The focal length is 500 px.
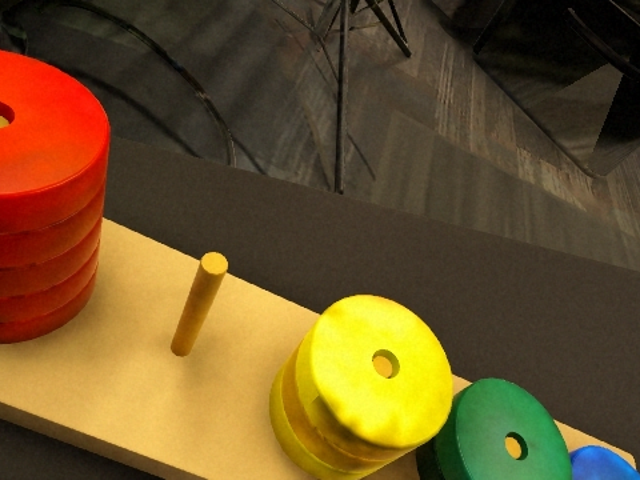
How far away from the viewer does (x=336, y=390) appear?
102 mm

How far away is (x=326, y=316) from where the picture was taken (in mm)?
112

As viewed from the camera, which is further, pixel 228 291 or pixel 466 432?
pixel 228 291

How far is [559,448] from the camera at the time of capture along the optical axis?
0.416ft

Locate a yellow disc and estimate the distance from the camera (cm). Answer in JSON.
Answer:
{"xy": [367, 324], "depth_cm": 11.5}

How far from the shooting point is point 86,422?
111mm

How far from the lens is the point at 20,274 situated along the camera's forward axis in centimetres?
9.5

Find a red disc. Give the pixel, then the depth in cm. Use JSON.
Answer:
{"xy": [3, 307], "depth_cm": 10.1}

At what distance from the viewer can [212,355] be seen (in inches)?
5.11

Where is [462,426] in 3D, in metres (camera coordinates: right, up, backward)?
(0.035, -0.046, -0.120)

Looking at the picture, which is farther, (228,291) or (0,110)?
(228,291)

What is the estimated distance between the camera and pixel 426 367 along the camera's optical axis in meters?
0.114

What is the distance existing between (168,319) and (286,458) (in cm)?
4.6

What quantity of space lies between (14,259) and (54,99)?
0.030 metres

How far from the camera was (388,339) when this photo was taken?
0.376 feet

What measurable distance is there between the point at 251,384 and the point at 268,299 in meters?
0.026

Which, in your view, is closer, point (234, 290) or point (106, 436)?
point (106, 436)

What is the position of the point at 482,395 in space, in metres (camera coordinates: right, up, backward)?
(0.043, -0.041, -0.128)
